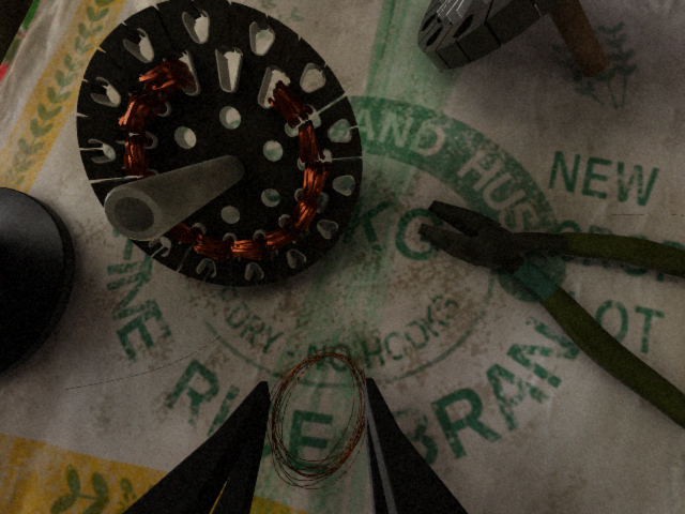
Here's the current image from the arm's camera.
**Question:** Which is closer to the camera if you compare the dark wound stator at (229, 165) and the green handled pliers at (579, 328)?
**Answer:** dark wound stator

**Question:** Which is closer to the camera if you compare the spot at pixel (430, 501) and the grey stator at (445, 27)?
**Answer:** spot at pixel (430, 501)

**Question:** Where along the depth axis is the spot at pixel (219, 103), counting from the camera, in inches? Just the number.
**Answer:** 4.7

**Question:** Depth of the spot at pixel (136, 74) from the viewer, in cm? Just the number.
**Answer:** 11.3

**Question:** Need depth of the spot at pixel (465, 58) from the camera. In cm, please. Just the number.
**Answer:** 14.5

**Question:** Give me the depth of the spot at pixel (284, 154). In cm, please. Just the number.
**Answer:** 13.1

